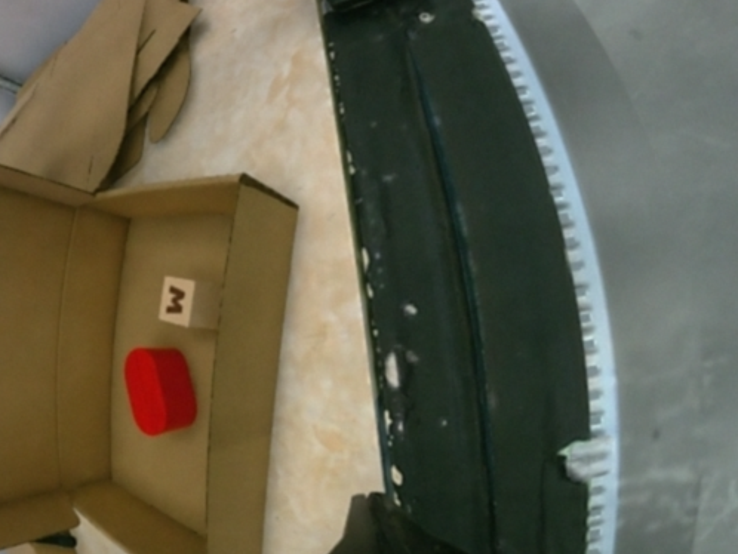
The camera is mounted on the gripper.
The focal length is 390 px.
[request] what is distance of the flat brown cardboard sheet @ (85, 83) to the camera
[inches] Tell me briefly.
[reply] About 13.6 in from the camera.
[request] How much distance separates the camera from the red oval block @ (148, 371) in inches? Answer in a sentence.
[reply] It's roughly 8.9 in from the lens.
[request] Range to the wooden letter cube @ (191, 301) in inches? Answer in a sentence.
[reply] Its depth is about 8.8 in.
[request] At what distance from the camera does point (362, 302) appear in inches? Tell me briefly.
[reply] 8.9 in from the camera.
